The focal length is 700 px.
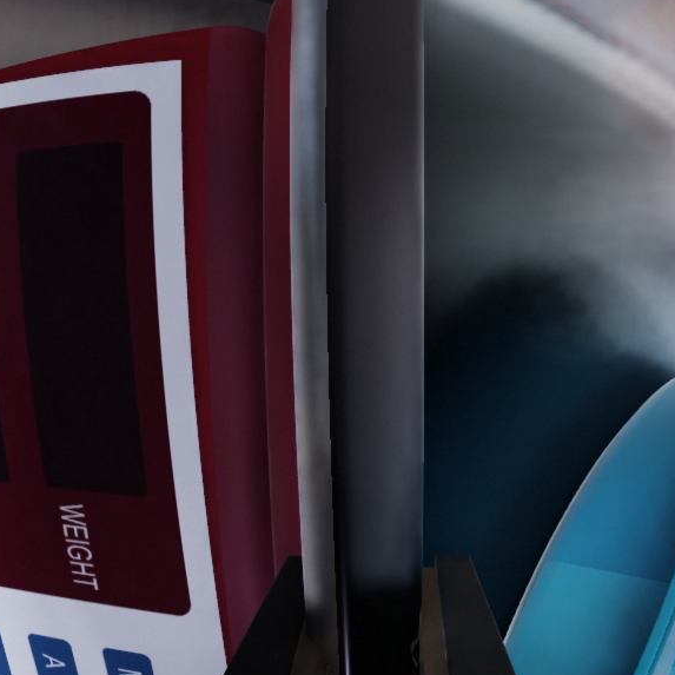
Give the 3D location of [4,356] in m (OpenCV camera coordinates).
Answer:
(-0.069, 0.001, 0.135)

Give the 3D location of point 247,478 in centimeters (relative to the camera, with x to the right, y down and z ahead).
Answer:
(-1.7, 2.7, 13.3)

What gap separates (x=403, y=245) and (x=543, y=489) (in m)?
0.077

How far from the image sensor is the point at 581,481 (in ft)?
0.428

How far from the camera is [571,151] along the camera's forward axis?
0.120 m

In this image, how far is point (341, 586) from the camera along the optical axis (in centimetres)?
5.7

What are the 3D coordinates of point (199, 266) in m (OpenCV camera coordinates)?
(-0.025, -0.013, 0.128)

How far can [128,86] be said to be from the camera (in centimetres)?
12.5

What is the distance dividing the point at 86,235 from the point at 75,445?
0.137ft

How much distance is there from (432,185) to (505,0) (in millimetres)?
36

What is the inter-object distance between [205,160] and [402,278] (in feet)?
0.252

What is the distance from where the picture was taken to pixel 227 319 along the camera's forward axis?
5.06 inches

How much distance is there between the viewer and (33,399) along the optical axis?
0.443 feet

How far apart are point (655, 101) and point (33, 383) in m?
0.145

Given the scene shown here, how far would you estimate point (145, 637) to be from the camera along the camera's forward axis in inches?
5.40

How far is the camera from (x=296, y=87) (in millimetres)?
55

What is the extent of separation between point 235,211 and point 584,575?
8.7cm

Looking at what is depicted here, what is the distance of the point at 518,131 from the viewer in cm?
10.9
